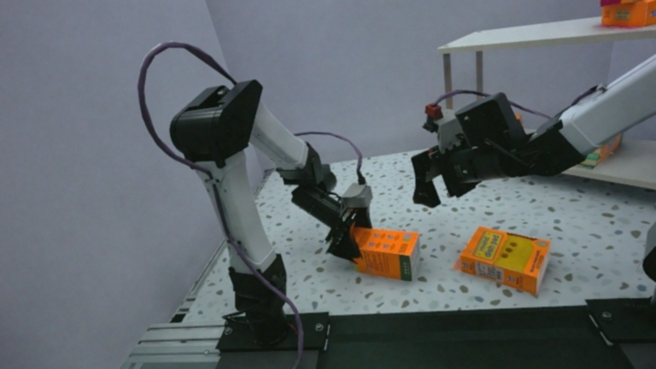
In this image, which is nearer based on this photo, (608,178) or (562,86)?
(608,178)

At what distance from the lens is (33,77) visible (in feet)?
1.790

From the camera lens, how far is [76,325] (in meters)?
0.566

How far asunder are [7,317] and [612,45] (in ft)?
4.978

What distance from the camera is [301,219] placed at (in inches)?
37.79

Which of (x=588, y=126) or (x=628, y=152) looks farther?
(x=628, y=152)

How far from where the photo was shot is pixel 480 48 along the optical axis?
2.585 ft

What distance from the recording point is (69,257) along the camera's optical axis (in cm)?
56.8

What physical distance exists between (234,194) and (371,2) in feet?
2.713

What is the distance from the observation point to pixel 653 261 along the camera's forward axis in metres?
0.427

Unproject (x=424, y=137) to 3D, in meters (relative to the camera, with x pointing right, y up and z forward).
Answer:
(0.345, 0.170, 1.207)

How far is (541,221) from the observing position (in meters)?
0.729

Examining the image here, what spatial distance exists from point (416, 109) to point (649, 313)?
0.832 m

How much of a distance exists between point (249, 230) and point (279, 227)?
0.438m

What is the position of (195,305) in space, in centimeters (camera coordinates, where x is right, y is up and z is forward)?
(-29.6, -26.9, 74.9)

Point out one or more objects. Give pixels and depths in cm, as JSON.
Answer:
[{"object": "orange sponge box", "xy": [404, 254], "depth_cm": 63.6}]

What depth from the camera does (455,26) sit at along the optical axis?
1025 mm

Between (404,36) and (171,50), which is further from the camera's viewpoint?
(404,36)
